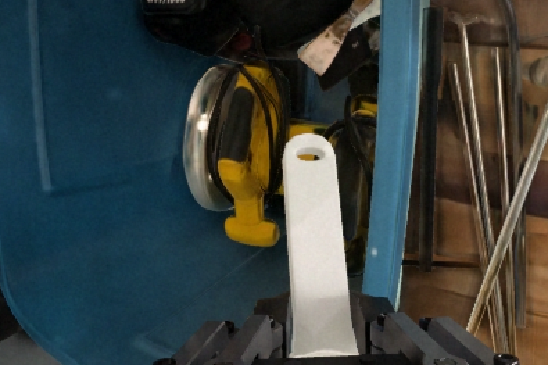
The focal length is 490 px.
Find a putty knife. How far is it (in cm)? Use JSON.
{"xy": [318, 57], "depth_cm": 70.8}
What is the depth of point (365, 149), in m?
0.576
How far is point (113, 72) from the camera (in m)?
0.697
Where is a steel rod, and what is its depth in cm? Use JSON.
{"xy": [493, 265], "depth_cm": 42.3}
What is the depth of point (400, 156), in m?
0.331
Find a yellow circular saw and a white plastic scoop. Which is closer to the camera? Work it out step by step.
Yellow circular saw: at (224, 151), depth: about 61.3 cm
White plastic scoop: at (317, 299), depth: about 20.7 cm
Depths: 20.7 < 61.3
Answer: white plastic scoop
